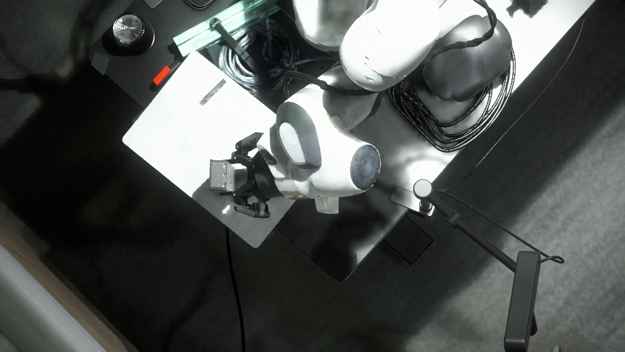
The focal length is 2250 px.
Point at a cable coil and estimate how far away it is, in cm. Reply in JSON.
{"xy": [478, 131], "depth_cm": 382.9}
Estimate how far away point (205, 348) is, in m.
4.71
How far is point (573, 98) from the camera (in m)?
4.74
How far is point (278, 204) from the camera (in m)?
3.79
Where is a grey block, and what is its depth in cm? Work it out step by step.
Pixel: (219, 175)
Edge pixels: (222, 160), (222, 192)
Size in the image = 192 - 160 = 32 px
Physical size ≈ 5.3 cm
Distance from the camera = focal length · physical size / size in the image = 2250 · 5.3 / 32 = 372.7 cm
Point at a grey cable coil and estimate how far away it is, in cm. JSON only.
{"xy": [254, 28], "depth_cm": 385.7}
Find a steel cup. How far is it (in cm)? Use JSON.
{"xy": [132, 43], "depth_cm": 383.1}
